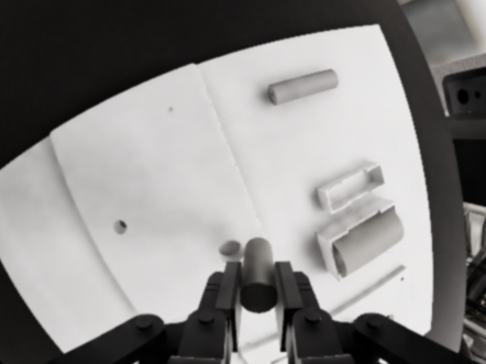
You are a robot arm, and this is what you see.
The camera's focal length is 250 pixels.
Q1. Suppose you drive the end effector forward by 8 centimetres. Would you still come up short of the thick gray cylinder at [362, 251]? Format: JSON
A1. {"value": false}

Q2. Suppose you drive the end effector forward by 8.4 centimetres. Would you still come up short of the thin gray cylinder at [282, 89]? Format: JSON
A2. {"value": false}

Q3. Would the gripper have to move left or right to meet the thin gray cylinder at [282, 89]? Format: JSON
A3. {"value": "right"}

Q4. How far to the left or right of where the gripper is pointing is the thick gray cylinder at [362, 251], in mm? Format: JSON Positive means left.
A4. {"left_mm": -73}

